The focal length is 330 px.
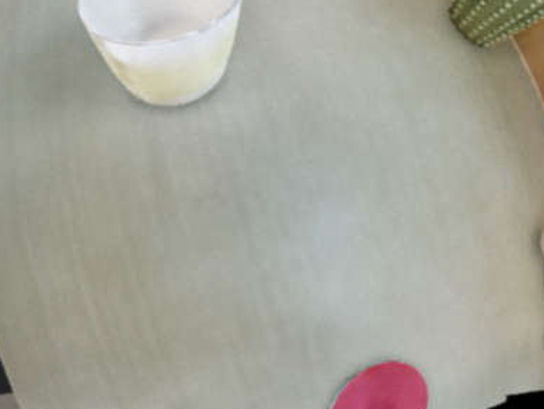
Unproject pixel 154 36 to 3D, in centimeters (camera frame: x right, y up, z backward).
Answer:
(-9.1, 13.3, -22.4)

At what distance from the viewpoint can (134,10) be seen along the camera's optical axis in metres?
0.199

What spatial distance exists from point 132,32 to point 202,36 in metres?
0.109

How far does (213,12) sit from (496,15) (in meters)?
0.260

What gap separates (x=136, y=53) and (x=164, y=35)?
0.100 meters

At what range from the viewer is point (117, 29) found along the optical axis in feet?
0.642

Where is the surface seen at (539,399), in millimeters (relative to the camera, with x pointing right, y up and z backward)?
(13, -9, -10)

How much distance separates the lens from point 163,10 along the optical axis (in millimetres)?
215

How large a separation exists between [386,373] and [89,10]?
0.316 meters

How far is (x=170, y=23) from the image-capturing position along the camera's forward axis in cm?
22.7

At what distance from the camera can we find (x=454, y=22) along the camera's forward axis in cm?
28.3

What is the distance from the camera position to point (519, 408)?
1.0 cm

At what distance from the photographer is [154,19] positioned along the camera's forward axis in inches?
8.62

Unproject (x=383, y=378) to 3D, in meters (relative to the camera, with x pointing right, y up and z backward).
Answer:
(0.084, -0.129, -0.212)

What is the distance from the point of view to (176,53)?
0.495ft

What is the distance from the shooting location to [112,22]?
0.185 meters
